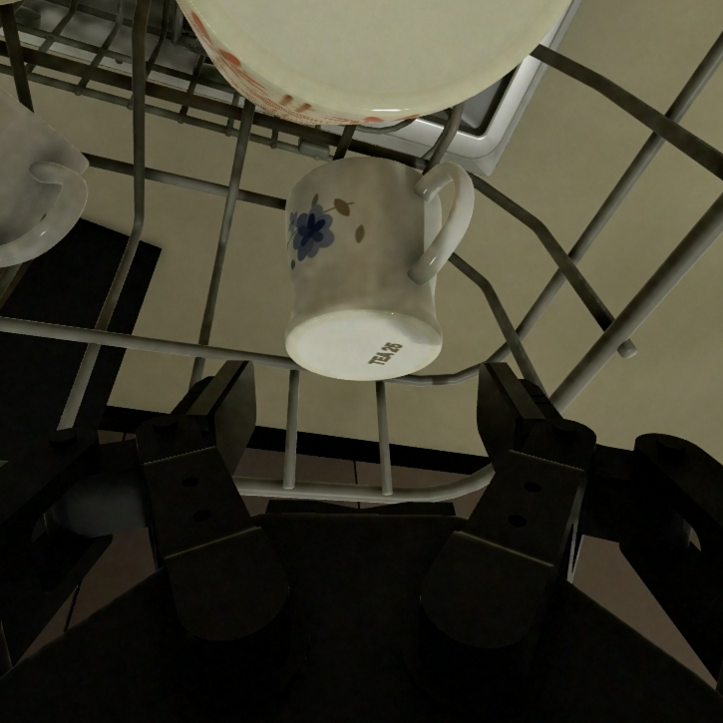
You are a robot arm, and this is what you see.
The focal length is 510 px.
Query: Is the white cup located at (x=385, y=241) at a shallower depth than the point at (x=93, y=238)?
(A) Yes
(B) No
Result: A
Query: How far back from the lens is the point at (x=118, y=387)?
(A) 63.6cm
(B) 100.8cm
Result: B
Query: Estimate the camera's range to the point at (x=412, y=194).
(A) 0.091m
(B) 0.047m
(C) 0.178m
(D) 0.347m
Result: C
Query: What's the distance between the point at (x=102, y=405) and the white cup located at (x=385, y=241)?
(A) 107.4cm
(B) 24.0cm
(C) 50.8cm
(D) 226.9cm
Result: C
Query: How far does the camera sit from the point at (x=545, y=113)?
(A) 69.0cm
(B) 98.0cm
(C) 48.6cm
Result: A
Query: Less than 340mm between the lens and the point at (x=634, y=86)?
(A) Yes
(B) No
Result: B
